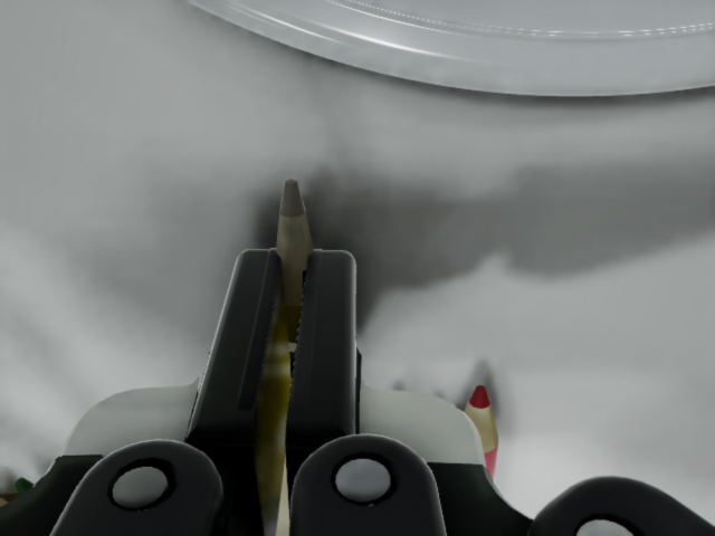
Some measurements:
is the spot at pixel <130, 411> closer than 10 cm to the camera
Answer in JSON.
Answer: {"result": true}
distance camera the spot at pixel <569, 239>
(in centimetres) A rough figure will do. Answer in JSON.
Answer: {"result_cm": 10}
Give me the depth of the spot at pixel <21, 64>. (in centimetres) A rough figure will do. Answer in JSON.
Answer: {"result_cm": 8}
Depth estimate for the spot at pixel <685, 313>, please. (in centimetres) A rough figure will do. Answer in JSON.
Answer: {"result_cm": 10}
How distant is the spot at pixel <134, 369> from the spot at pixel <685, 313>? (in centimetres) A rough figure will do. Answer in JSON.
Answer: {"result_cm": 9}
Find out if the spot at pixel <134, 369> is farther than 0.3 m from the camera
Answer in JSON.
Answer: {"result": false}
